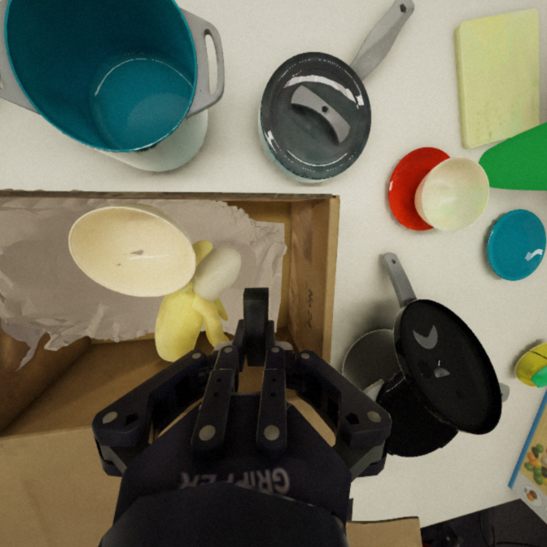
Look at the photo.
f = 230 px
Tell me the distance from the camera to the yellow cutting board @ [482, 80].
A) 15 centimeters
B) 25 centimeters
B)

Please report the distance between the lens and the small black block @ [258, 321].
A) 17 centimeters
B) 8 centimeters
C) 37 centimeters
A)

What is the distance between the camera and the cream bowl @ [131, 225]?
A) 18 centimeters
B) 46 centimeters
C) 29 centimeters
A)

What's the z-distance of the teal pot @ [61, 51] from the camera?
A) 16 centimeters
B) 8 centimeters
A)

